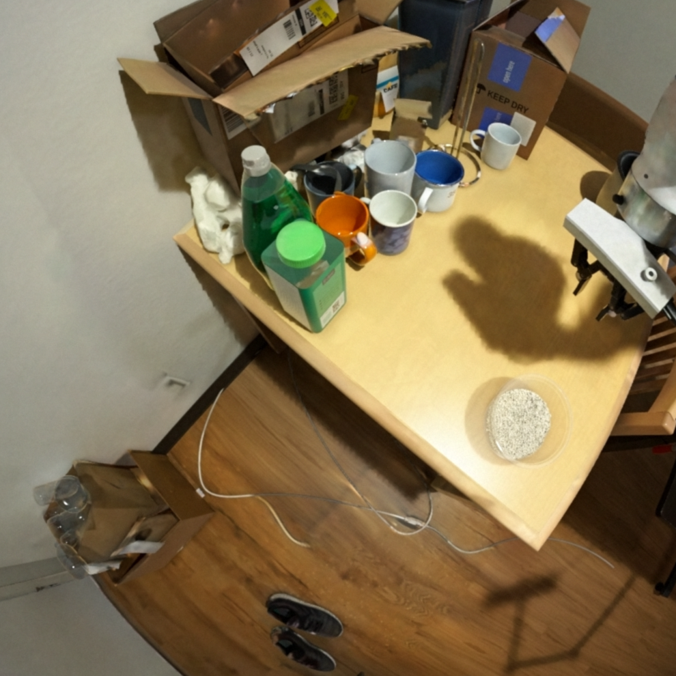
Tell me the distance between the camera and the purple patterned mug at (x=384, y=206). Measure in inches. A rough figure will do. 23 inches
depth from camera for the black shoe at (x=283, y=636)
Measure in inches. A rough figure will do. 38 inches
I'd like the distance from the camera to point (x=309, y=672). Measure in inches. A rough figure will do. 38 inches
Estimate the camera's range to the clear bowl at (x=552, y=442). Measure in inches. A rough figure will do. 18 inches
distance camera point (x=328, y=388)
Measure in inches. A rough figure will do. 52 inches
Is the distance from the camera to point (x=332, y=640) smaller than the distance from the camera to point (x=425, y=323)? No
